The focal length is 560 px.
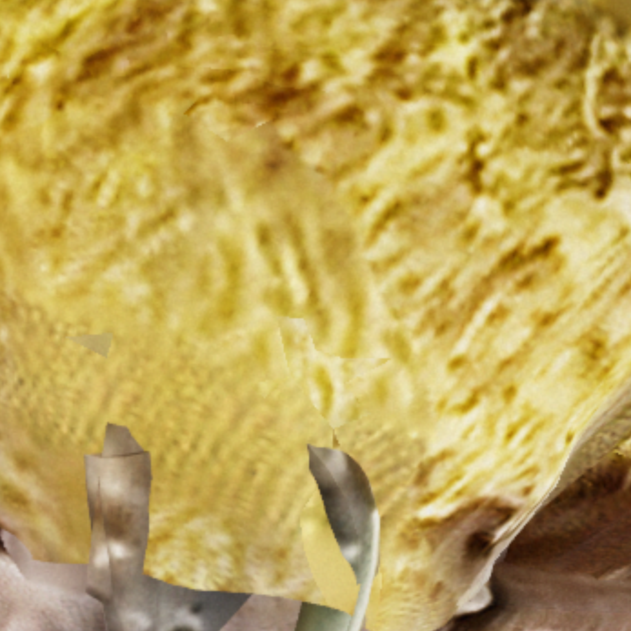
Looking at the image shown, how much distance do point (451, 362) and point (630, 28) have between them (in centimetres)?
8.7

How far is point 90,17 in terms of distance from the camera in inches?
3.57

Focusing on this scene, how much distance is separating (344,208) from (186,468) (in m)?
0.059

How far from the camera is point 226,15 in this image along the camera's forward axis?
0.307 ft

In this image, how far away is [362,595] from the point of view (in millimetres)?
117

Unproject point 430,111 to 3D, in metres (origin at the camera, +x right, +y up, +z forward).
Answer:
(0.021, 0.037, 0.095)

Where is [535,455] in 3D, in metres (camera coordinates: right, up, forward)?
(0.052, -0.031, 0.120)

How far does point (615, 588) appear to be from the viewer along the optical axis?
6.45 inches

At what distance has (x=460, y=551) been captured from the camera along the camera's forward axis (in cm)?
12.9

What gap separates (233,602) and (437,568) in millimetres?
52

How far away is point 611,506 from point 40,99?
0.176 metres

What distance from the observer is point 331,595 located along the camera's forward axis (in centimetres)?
11.1

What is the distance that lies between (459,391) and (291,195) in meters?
0.053

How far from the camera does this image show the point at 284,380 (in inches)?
4.03

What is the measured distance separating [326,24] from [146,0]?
3.4 centimetres

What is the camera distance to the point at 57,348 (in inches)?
4.02

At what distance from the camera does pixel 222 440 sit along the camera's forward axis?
10.4cm

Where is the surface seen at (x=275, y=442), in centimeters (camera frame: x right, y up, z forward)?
(-0.8, -2.4, 10.4)
